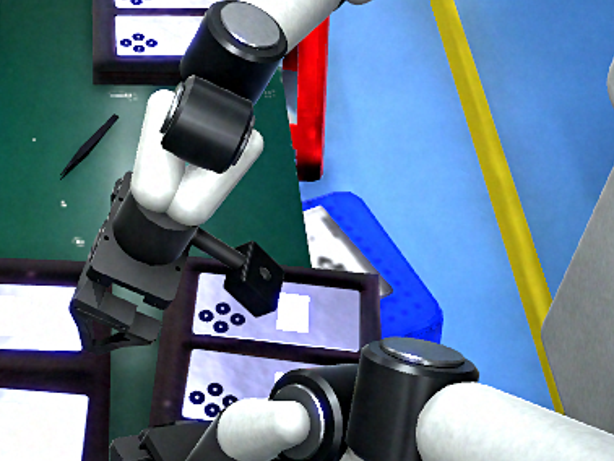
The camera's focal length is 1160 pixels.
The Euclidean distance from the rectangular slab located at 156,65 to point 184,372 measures 429 mm.
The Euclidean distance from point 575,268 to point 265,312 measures 267 mm.
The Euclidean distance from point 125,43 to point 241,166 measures 597 mm.
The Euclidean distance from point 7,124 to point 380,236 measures 563 mm.
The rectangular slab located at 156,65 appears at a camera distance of 1337 mm.
